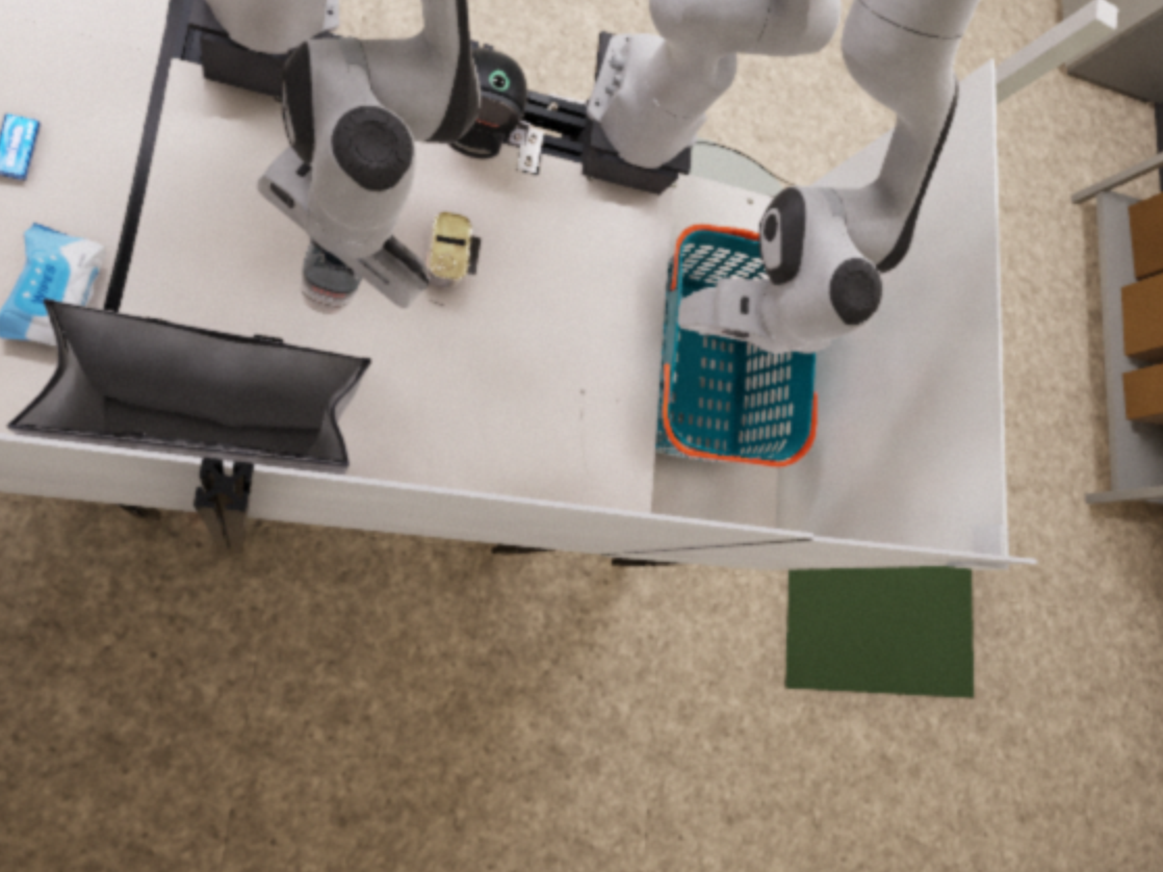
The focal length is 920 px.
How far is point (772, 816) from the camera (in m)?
2.244
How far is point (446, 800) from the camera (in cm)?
197.5
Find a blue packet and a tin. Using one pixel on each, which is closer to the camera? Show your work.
Blue packet: pixel (9, 140), depth ≈ 117.2 cm
Tin: pixel (446, 273), depth ≈ 132.1 cm
Depths: 117.2 < 132.1
Closer: blue packet
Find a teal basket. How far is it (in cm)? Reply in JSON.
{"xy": [731, 236], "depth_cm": 151.8}
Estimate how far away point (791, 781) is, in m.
2.281
